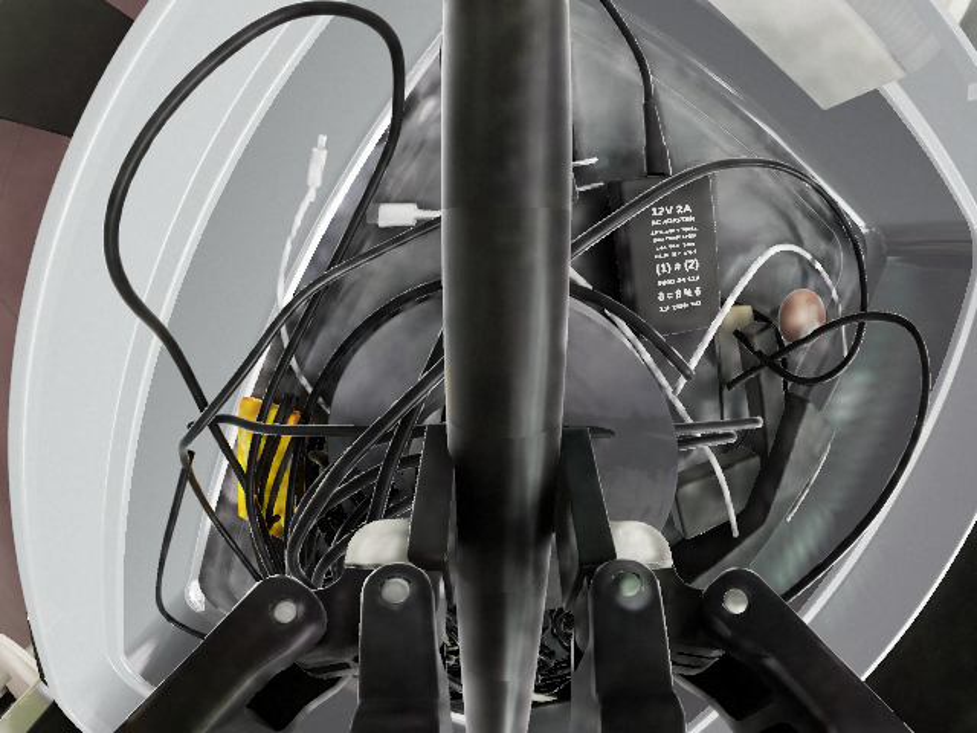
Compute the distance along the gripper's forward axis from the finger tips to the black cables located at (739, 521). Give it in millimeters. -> 67
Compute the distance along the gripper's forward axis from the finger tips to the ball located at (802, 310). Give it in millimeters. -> 106
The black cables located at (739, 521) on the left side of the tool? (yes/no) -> no
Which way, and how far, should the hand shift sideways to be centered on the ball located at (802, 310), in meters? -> right: 0.167
